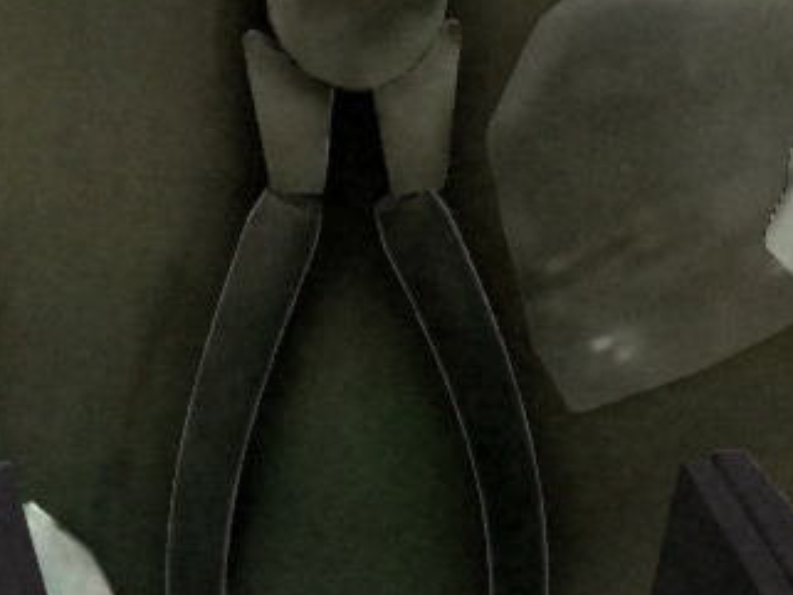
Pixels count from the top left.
Q1. How far away is the pliers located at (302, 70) from the hand's fingertips?
[A] 6.8 cm [B] 13.8 cm
A1. A

Q2. Could you tell me how far to the left or right pixel (263, 122) is from the fingers?
A2. 1.4 cm left

Q3. I need the approach-axis distance from the fingertips to pixel (263, 122).
[A] 3.2 cm [B] 5.4 cm [C] 1.9 cm [D] 9.2 cm
A3. B

